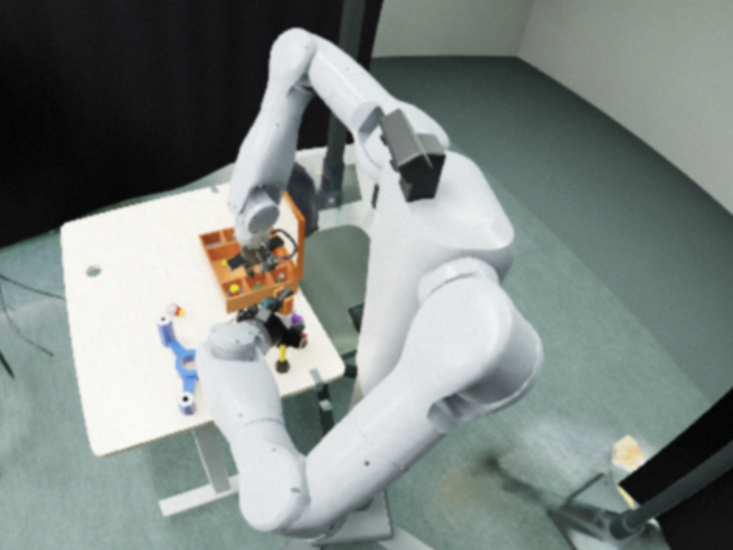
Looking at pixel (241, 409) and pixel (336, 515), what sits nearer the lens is pixel (336, 515).
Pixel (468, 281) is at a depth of 486 mm.
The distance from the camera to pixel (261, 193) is 949 mm.
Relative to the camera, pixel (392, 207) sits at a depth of 613 mm.
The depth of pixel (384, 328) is 675 mm.
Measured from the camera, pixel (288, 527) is 489 mm away.
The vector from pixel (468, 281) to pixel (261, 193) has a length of 582 mm.
